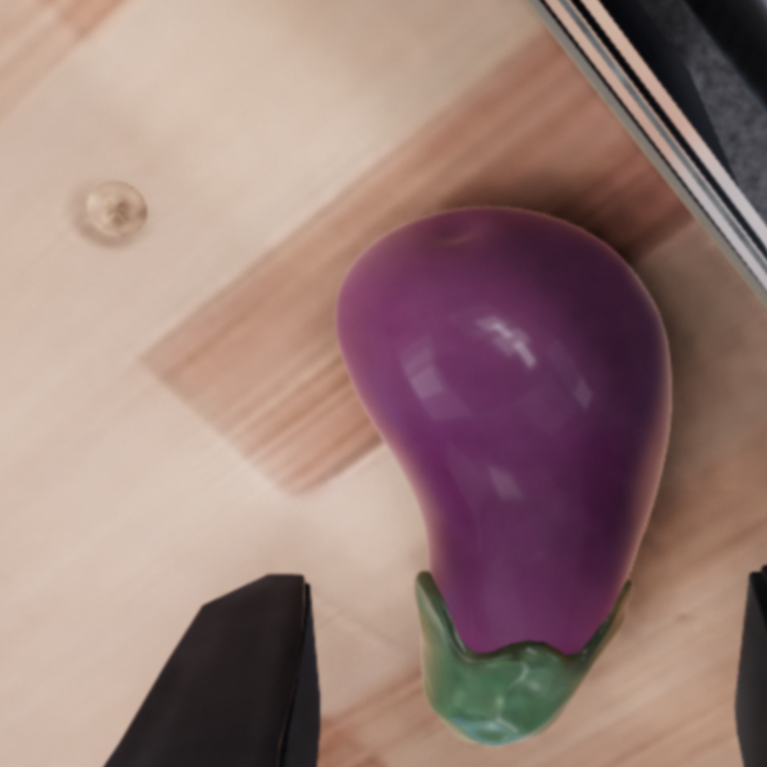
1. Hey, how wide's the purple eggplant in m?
0.032
